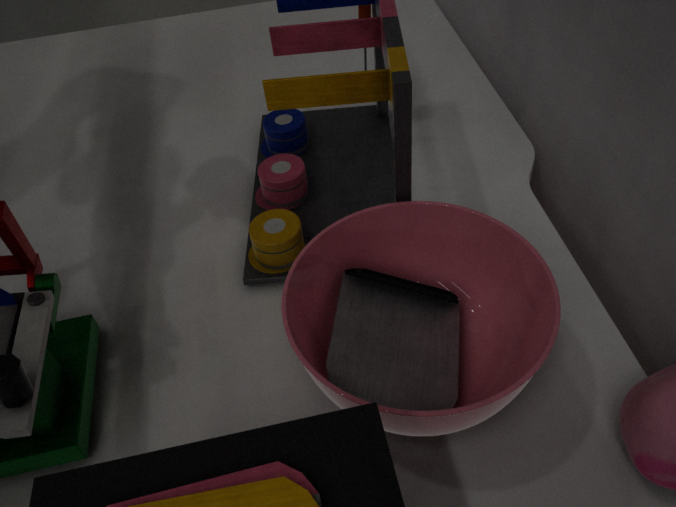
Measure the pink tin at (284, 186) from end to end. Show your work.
Real span ≈ 4.6 cm
Edge pixels: (277, 153), (289, 207)
Span in pixels = √((289 − 277)² + (207 − 153)²) = 55 px
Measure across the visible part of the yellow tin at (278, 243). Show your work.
Real span ≈ 4.5 cm
Edge pixels: (270, 210), (285, 268)
Span in pixels = √((285 − 270)² + (268 − 210)²) = 60 px
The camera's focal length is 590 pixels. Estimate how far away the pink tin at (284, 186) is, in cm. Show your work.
Depth = focal length × real span / span in pixels = 590 × 4.6 / 55 = 49.3 cm
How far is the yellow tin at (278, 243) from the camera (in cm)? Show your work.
Depth = focal length × real span / span in pixels = 590 × 4.5 / 60 = 44.2 cm
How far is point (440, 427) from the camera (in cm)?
28.7
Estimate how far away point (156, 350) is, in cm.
40.3
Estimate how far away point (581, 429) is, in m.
0.338
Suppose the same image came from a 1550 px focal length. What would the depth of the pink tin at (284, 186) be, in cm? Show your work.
Depth = focal length × real span / span in pixels = 1550 × 4.6 / 55 = 129.6 cm
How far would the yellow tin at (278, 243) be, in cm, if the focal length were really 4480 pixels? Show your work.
Depth = focal length × real span / span in pixels = 4480 × 4.5 / 60 = 336.0 cm
